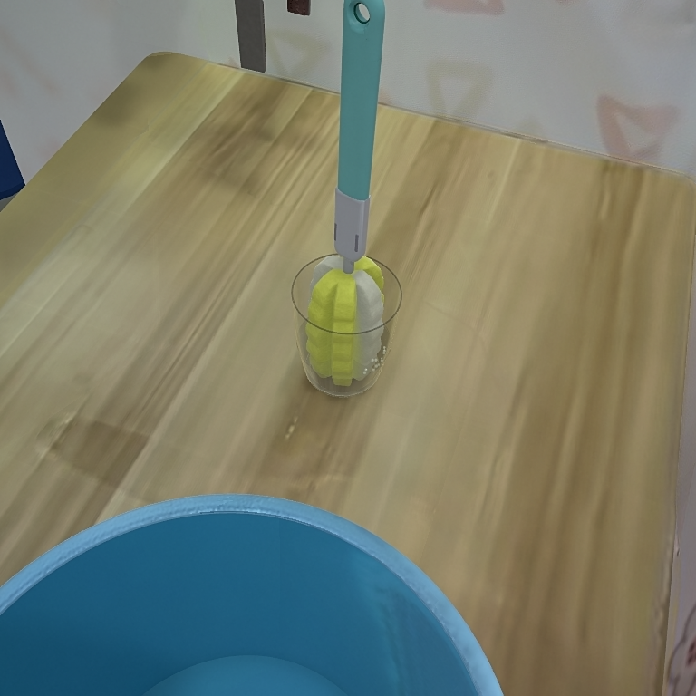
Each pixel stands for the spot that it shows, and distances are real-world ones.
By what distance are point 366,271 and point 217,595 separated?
22.5 cm

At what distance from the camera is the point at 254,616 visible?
33.8cm

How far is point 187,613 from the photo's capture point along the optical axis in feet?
1.074

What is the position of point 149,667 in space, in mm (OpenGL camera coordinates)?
(-95, -154, -344)

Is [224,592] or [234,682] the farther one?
[234,682]

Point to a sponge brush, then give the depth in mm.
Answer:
(347, 289), 449 mm

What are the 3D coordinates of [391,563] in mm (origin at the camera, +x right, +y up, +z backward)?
(16, -80, -266)

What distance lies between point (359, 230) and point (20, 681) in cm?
27.9

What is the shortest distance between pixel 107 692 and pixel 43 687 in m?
0.049

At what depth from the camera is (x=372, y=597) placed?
28.7 centimetres

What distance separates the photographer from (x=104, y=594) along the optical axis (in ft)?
0.946

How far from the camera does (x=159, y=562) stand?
29.2cm

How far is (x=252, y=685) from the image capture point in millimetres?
360

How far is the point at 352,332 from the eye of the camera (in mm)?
466

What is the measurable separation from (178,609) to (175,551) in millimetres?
48

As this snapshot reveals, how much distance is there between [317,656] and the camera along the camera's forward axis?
351mm

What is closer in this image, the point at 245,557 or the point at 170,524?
the point at 170,524

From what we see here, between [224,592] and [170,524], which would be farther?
[224,592]
